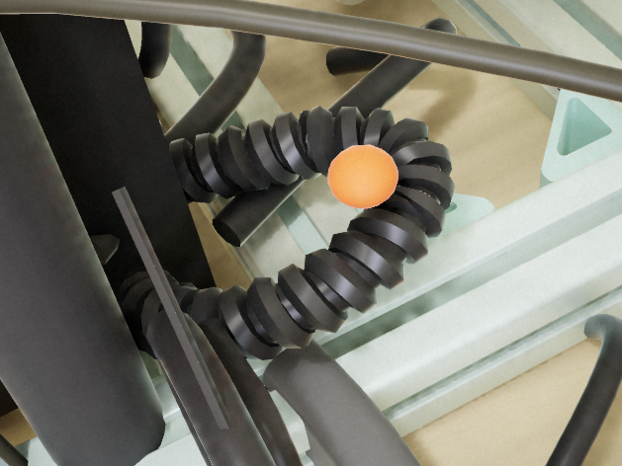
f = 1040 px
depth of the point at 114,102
The point at 114,102 lies at roughly 271 millimeters from the camera.
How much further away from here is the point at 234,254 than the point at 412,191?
The difference in camera distance, the point at 234,254 minus the point at 412,191, is 87 millimeters.
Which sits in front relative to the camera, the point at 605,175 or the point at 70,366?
The point at 605,175 and the point at 70,366 differ in depth, and the closer of them is the point at 70,366.
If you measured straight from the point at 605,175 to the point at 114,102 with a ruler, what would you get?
The estimated distance from the point at 114,102 to the point at 605,175 is 159 millimeters.
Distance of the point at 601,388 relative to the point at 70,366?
Between the point at 70,366 and the point at 601,388, the distance is 133 millimeters.
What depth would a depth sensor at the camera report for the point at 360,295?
The distance between the lens and the point at 360,295 is 266 millimeters.
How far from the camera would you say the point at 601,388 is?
The point at 601,388 lies at roughly 266 millimeters from the camera.
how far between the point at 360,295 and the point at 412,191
As the crow flies, the point at 360,295 to the point at 412,191 is 32 millimeters.
